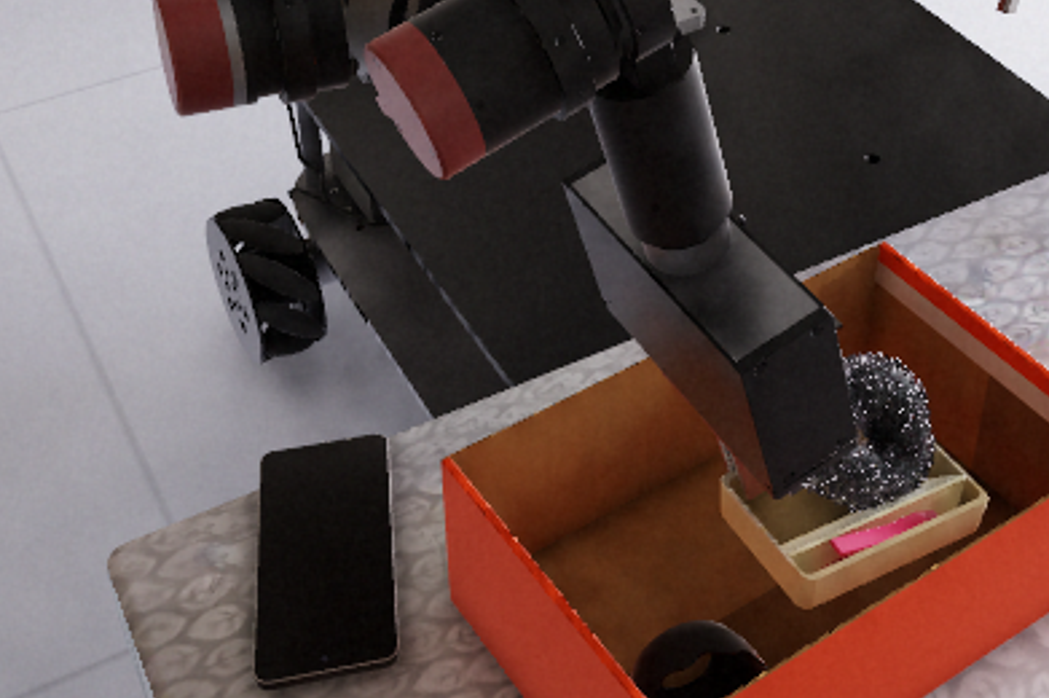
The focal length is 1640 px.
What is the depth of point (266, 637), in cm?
83.1
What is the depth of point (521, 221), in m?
1.263
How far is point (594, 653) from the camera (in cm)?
71.0
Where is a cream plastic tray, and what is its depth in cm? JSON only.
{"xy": [803, 532], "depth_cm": 77.1}
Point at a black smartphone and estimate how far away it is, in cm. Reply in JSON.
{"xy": [323, 535], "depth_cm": 88.3}
